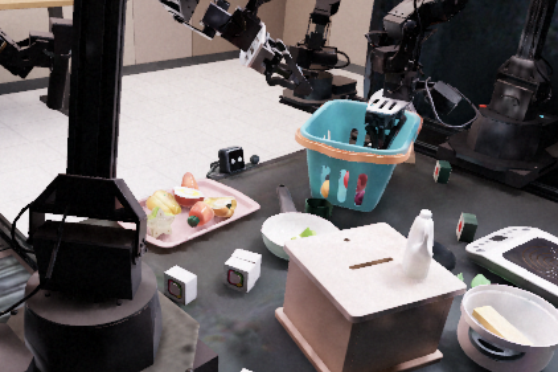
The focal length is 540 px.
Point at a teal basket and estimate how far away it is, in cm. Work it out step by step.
Position in the image: (377, 162)
Endpoints: (299, 143), (397, 163)
Apparent size = √((397 - 299)² + (163 - 143)²) = 100 px
Actual size ≈ 16.1 cm
Depth = focal length · actual size / apparent size = 540 · 16.1 / 100 = 86.9 cm
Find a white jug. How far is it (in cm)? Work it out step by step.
Position in the image: (418, 246)
Endpoints: (412, 279), (427, 210)
Apparent size = √((427 - 412)² + (279 - 210)²) = 71 px
Actual size ≈ 7.5 cm
Depth = focal length · actual size / apparent size = 540 · 7.5 / 71 = 57.0 cm
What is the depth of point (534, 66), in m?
1.005
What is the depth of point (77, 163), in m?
0.482
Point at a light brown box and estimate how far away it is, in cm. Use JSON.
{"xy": [362, 332], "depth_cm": 55.4}
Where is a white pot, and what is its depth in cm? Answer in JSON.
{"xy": [497, 352], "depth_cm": 58.4}
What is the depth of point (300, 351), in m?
0.637
